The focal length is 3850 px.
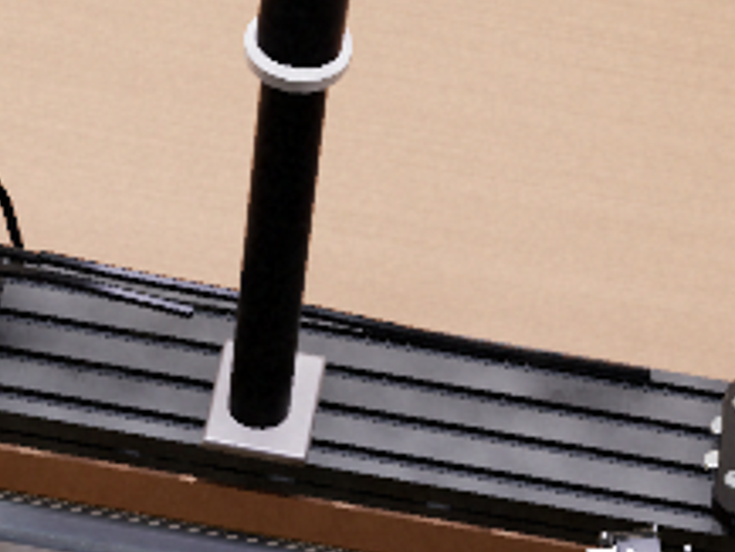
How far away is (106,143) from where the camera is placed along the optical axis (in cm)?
164.6

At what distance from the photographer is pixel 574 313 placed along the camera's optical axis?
1610 mm

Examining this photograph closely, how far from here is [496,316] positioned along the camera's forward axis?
160.4 cm

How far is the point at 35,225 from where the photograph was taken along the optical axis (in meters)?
1.610

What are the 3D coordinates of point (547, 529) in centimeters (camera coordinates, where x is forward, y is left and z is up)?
(152.5, -7.1, -10.0)

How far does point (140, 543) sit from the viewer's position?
148.0 centimetres

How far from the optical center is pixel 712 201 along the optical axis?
1.662 m

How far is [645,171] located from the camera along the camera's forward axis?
1.670 m

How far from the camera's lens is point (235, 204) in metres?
1.630

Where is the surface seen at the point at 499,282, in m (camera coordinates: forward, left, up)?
(1.617, -0.055, -0.003)

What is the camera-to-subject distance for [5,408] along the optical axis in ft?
4.970

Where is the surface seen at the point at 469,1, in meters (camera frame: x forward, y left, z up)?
(1.729, -0.045, 0.123)
